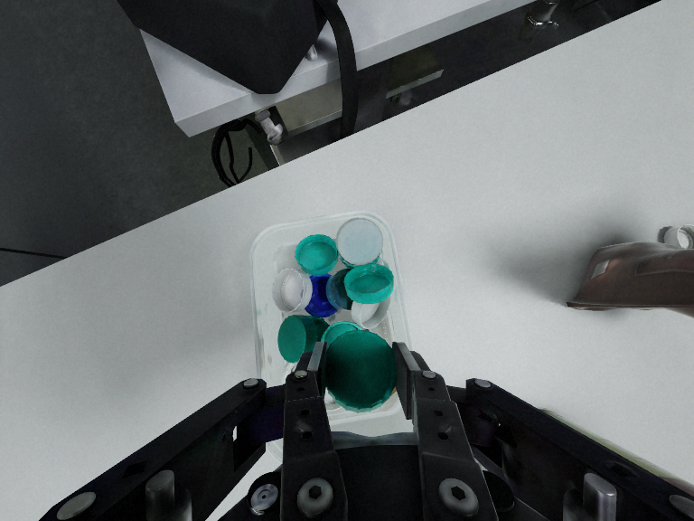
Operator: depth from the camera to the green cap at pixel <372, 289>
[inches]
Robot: approx. 8.0 in
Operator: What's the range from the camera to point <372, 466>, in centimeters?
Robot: approx. 6.1 cm
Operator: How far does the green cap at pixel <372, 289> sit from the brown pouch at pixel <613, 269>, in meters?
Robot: approx. 0.205 m
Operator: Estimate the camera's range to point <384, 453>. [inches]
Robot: approx. 2.6 in
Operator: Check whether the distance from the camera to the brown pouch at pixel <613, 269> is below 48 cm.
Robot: yep
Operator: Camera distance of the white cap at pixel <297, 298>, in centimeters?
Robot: approx. 22.7 cm
